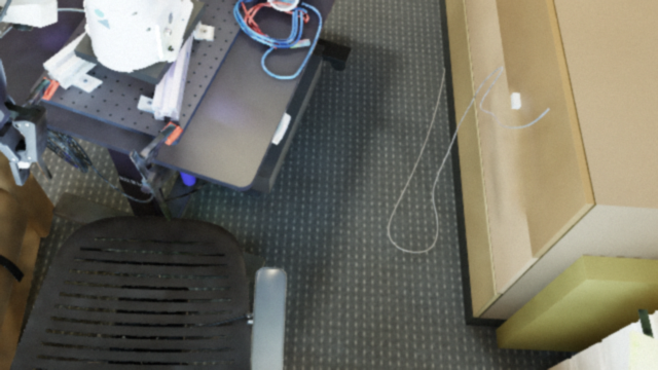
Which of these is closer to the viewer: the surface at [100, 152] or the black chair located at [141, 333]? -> the black chair located at [141, 333]
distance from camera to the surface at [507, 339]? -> approx. 5.4 ft
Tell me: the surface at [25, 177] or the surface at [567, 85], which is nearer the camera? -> the surface at [25, 177]
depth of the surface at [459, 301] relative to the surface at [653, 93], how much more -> approx. 1.8 ft
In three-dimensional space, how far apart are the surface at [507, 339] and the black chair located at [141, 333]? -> approx. 3.1 ft
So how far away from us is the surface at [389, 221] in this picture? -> approx. 6.1 ft
